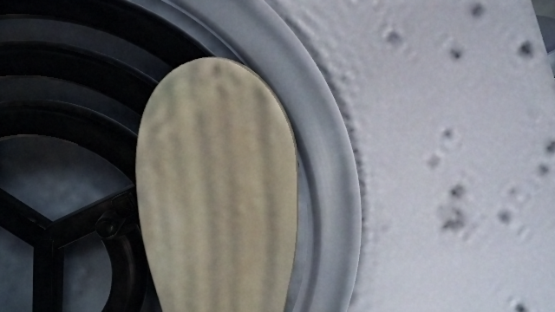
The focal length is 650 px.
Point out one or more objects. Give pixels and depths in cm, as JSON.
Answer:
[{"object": "light wooden spoon", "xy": [236, 142], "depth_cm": 12.2}]

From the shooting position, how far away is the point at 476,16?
0.140m

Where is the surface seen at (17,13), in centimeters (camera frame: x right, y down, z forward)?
(-4.8, -2.6, 12.0)

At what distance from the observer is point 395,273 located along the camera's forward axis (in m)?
0.151

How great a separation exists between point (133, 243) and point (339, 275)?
0.044 metres

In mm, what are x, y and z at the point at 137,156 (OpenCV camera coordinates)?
(-26, 0, 122)

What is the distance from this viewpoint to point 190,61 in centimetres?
12.2

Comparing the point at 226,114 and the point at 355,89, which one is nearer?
the point at 226,114

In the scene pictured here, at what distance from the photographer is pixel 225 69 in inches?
4.63

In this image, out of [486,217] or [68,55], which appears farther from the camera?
[486,217]

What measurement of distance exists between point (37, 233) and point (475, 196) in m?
0.096

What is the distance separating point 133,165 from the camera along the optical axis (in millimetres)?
125

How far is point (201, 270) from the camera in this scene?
12.9 centimetres

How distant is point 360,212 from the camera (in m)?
0.142

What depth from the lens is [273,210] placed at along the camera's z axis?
4.87 inches

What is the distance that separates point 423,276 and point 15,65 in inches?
3.89

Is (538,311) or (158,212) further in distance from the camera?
(538,311)
